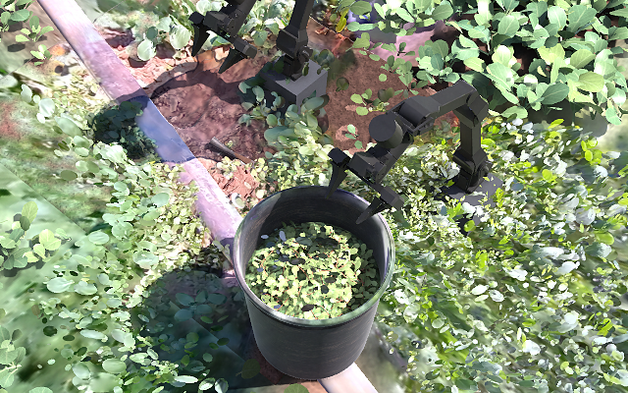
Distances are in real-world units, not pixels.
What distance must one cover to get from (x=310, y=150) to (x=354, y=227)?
436 mm

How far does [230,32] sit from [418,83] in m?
0.78

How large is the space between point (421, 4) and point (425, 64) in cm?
24.6

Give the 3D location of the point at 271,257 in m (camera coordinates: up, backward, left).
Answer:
(-0.137, -2.109, 0.095)

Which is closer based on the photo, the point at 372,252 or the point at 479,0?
the point at 372,252

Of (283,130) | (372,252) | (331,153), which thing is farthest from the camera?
(283,130)

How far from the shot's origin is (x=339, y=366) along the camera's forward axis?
219.8 cm

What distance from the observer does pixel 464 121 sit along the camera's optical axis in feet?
7.24

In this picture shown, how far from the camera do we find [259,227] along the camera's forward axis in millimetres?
2115

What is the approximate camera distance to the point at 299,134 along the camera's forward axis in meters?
2.56

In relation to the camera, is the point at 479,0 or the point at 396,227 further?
the point at 479,0

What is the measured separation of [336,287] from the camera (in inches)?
80.87

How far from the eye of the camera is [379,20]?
3.01 m

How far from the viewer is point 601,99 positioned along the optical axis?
2.83 metres

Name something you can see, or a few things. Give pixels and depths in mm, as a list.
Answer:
- leafy plant [444,216]: 2442 mm
- dark grey bucket [322,315]: 2022 mm

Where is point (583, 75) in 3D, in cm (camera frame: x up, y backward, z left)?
(36.5, -283.9, -81.0)

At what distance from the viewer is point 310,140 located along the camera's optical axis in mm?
2624

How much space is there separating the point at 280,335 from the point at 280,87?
2.977 feet
